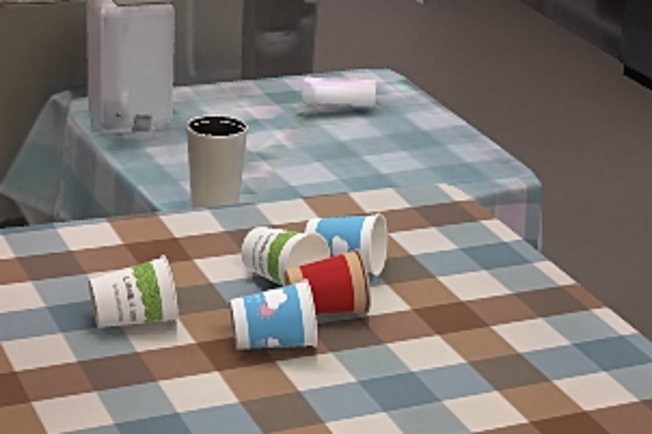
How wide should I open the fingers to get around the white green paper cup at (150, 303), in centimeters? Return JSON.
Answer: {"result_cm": 6}
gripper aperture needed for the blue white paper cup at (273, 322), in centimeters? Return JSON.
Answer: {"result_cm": 6}
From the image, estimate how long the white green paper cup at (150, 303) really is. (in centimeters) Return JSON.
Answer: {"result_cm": 9}
